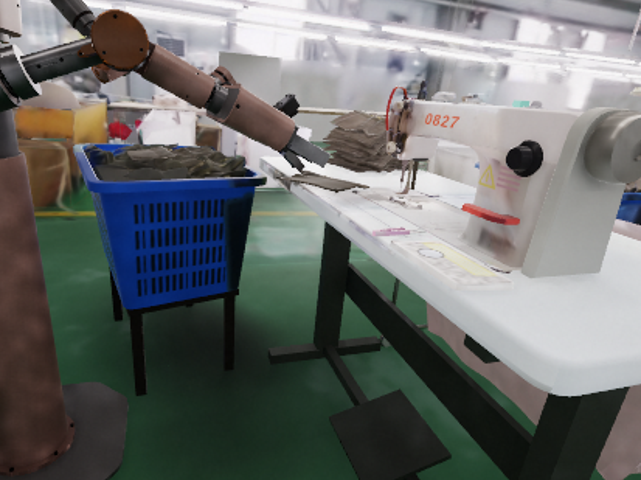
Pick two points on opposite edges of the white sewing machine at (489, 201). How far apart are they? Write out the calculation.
True size ~ 23.8 cm
Endpoints: (481, 260), (503, 105)
Size in the image = sqrt((503 - 481)**2 + (260 - 105)**2) = 157 px
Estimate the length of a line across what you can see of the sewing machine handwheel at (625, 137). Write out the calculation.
True size ~ 8.5 cm
Endpoints: (616, 184), (631, 110)
Size in the image = sqrt((631 - 616)**2 + (184 - 110)**2) = 76 px
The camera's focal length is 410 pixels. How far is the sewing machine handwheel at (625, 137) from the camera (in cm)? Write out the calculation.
Distance from the camera = focal length * true size / size in the image = 410 * 8.5 / 76 = 45.9 cm
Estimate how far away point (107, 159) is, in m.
1.460
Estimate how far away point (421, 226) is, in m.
0.762
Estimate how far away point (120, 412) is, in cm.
126.1
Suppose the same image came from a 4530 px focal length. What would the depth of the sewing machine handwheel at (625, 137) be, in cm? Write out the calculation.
Distance from the camera = focal length * true size / size in the image = 4530 * 8.5 / 76 = 506.6 cm
